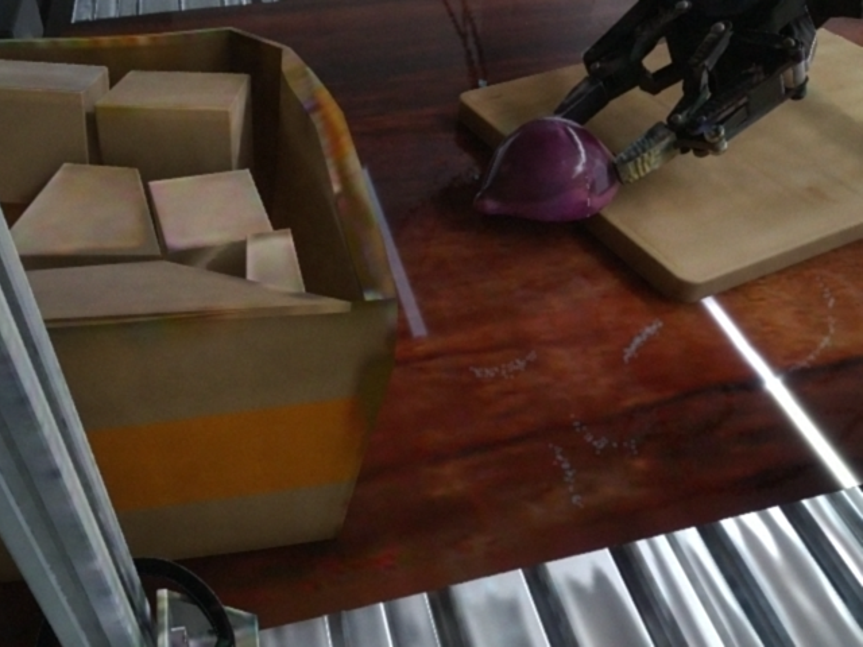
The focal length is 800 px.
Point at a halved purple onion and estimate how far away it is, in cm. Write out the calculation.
Pixel: (540, 175)
Edges: (529, 218), (541, 118)
Apparent span = sqrt((541 - 529)**2 + (218 - 118)**2) = 101 px
Actual span ~ 6.0 cm
Depth = focal length * actual span / apparent span = 800 * 6.0 / 101 = 47.5 cm
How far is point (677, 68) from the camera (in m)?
0.502
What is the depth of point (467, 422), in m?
0.377
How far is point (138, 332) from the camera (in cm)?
23.4
